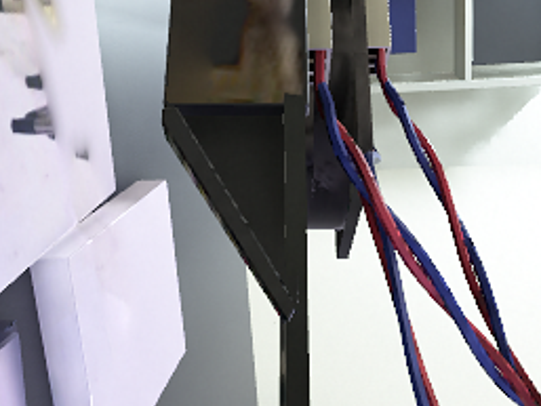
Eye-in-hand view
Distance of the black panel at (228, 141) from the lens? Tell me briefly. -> The depth of the black panel at (228, 141) is 7.6 centimetres.
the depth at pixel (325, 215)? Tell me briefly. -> Along the camera's viewing axis, pixel (325, 215) is 11.1 centimetres out.
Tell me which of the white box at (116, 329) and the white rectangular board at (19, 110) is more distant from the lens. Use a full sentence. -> Ranking the white box at (116, 329) and the white rectangular board at (19, 110) by depth, the farther comes out as the white box.
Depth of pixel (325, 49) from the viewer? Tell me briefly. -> Measured from the camera, pixel (325, 49) is 8.8 centimetres away.
